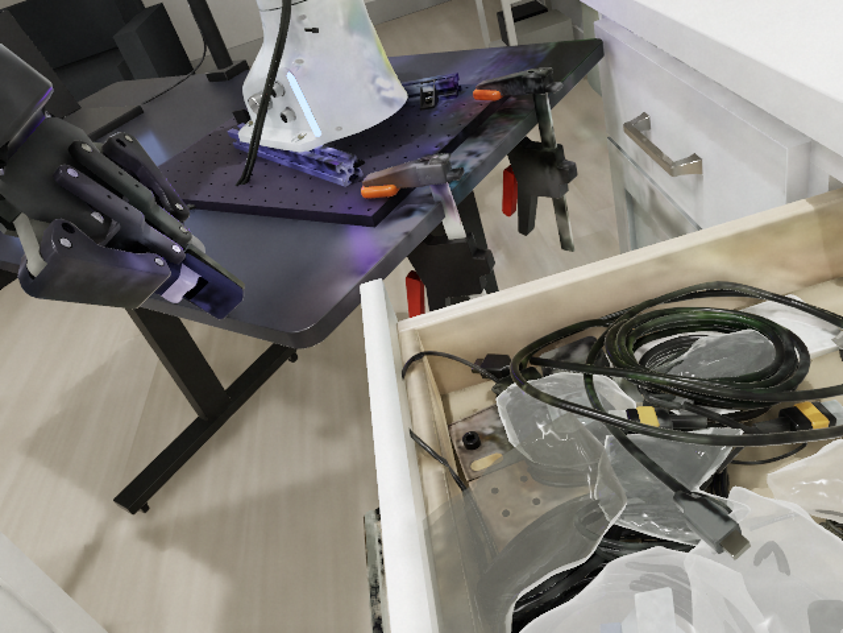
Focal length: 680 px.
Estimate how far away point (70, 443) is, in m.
1.966
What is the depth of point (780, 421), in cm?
42.6
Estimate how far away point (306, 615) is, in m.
1.317
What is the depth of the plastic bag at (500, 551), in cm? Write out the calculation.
Actual size ≈ 12.0 cm
Edge pixels: (434, 606), (609, 462)
Size in the image = √((609 - 434)² + (606 - 462)²) = 227 px
Depth = focal length · actual size / size in the image = 680 · 12.0 / 227 = 35.9 cm
